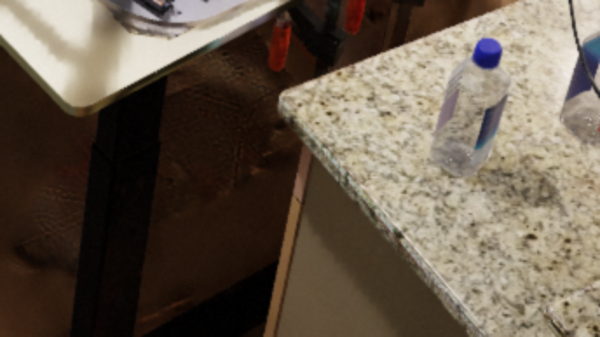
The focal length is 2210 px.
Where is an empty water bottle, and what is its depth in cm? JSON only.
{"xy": [482, 98], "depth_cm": 244.0}
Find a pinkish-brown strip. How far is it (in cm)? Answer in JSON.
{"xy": [306, 170], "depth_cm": 264.2}
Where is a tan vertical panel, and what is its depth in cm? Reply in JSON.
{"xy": [278, 290], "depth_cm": 280.5}
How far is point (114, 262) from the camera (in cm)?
296.7
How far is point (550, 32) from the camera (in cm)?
273.6
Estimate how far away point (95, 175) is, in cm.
286.0
